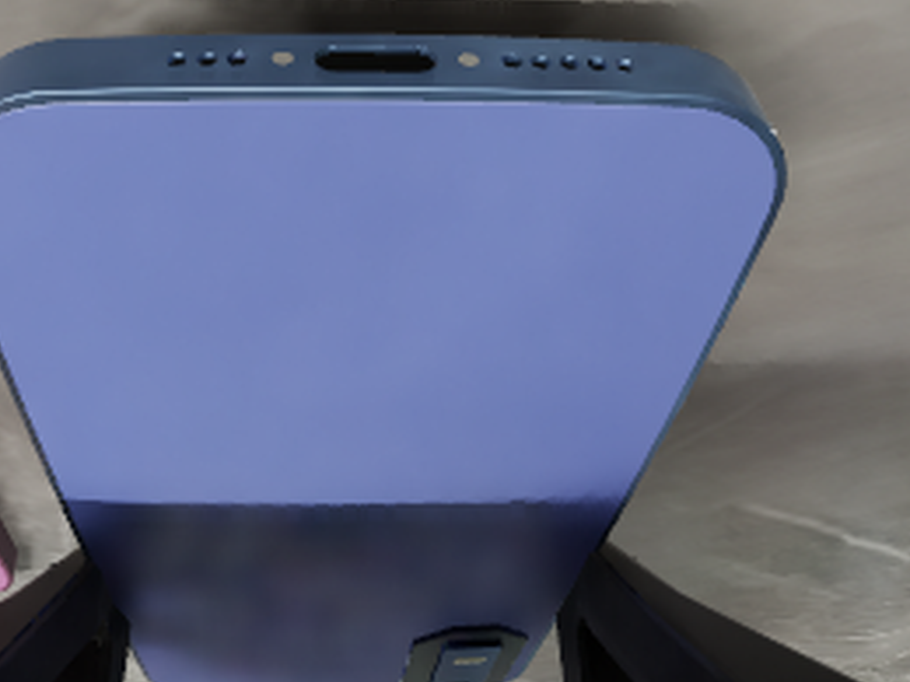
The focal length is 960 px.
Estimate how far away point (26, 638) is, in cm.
9.9
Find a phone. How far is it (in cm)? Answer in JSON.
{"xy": [383, 292], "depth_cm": 8.4}
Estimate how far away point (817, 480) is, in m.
0.18
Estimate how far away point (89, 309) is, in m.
0.09
